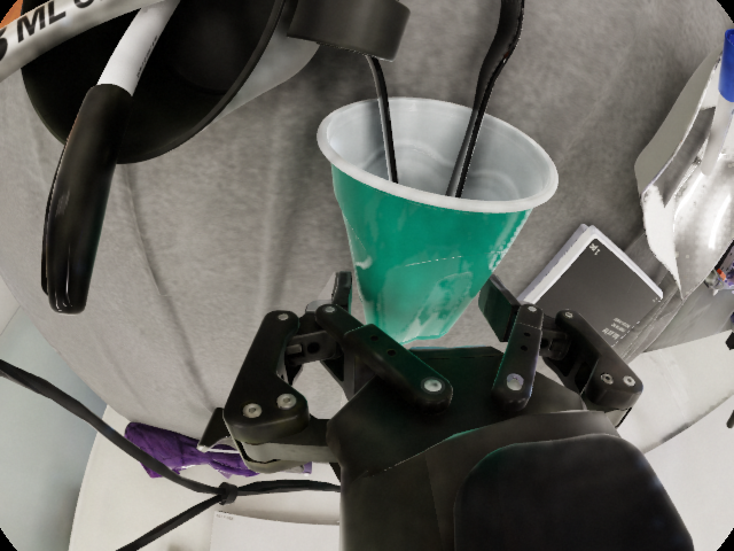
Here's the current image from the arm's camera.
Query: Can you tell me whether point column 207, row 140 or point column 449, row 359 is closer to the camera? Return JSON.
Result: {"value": "point column 449, row 359"}
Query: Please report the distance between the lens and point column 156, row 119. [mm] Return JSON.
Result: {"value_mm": 75}
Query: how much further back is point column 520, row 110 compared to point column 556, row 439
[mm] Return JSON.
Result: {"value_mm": 103}
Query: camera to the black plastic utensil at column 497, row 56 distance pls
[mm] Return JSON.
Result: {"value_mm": 112}
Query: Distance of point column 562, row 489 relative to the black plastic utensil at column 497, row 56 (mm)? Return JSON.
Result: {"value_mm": 162}
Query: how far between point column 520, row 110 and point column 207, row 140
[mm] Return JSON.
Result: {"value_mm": 181}
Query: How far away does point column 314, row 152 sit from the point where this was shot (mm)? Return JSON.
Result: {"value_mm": 161}
